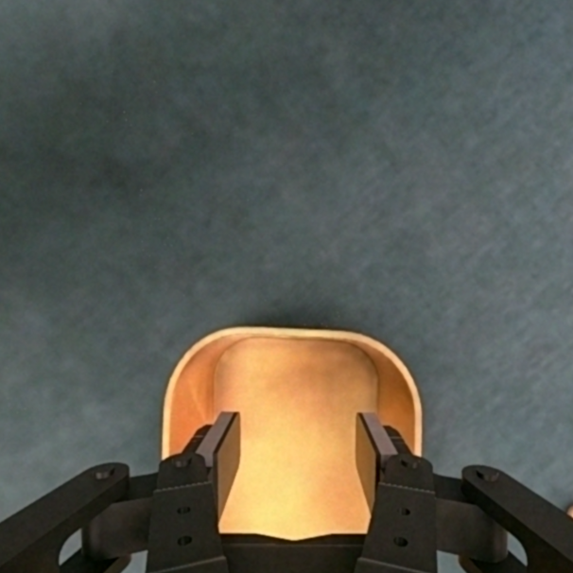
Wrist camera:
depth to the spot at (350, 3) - 0.216 m
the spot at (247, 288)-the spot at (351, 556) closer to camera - The spot at (351, 556)
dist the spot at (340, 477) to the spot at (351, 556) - 0.164 m
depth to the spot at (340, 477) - 0.219 m
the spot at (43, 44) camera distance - 0.225 m
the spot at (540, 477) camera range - 0.220 m
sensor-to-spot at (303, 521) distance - 0.221 m
